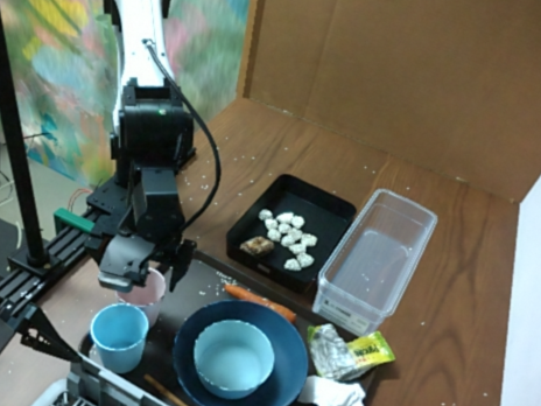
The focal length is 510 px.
camera proximity pixel <213, 333> vs the black bin located at <331, 224>	pixel <213, 333>
depth gap pixel <30, 128> vs the clear plastic bin located at <365, 288> (meters)	1.115
closest between the blue cup located at <117, 322> and pixel <36, 156>	blue cup located at <117, 322>
measured depth of pixel <461, 43> (meters)	1.136
lens-to-pixel <420, 335> distance (meters)	0.910
pixel <139, 147> depth (meters)	0.601
